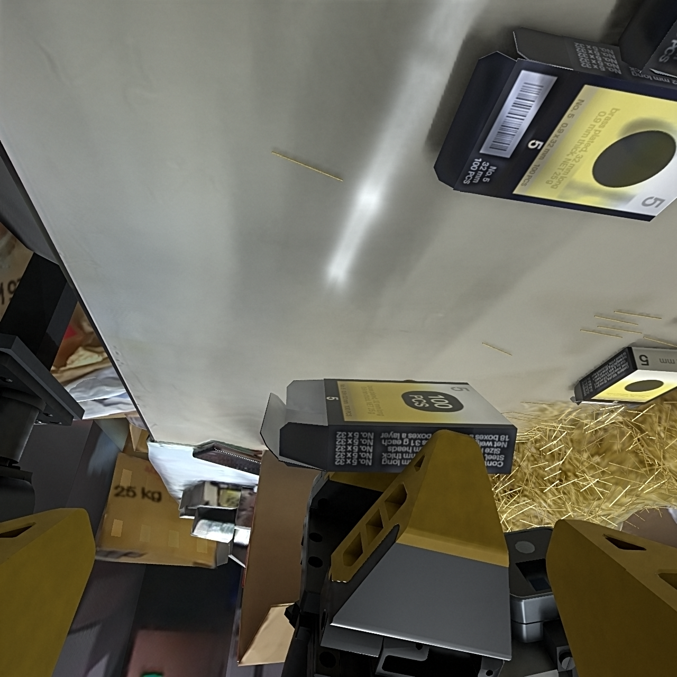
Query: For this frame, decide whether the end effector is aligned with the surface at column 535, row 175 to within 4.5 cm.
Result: No
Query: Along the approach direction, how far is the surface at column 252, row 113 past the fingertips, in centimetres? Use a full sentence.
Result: The remaining forward travel before the fingers are even with the surface at column 252, row 113 is 11.6 cm.
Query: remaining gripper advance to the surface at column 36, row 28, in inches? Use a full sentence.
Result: The remaining forward travel before the fingers are even with the surface at column 36, row 28 is 4.0 in.
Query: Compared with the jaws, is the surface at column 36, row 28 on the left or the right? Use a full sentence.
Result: Compared with the jaws, the surface at column 36, row 28 is off to the left.
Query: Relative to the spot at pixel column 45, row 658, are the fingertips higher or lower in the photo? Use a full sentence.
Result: The fingertips are higher in the photo.
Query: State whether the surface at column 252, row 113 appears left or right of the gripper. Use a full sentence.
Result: In this image, the surface at column 252, row 113 sits on the gripper's left.
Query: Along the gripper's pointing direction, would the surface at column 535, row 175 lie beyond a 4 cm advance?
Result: Yes
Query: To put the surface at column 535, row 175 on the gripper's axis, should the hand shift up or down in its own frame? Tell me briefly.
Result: Shift up.
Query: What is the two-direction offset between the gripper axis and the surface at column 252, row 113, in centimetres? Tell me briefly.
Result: You'd move 2.9 cm left and 8.6 cm up.
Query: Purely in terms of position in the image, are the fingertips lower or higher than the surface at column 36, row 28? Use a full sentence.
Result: The fingertips are lower in the image.
